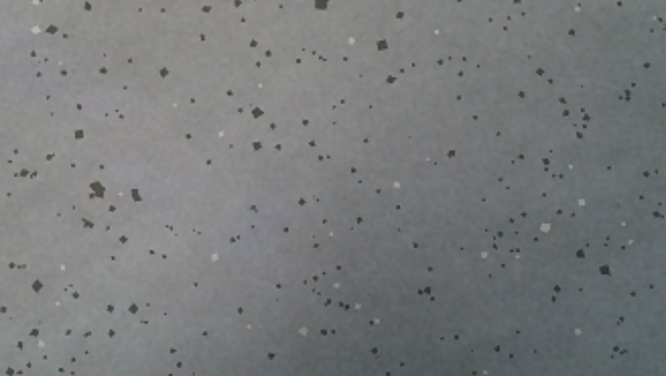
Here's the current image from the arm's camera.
the point at (279,358) z-depth	21.8 cm
the point at (392,137) camera range	22.6 cm
dist the point at (401,92) to the point at (640,155)	4.4 cm
Euclidean the point at (100,171)–the point at (11,244)	2.0 cm
the point at (279,358) / the point at (49,39) distance	7.2 cm
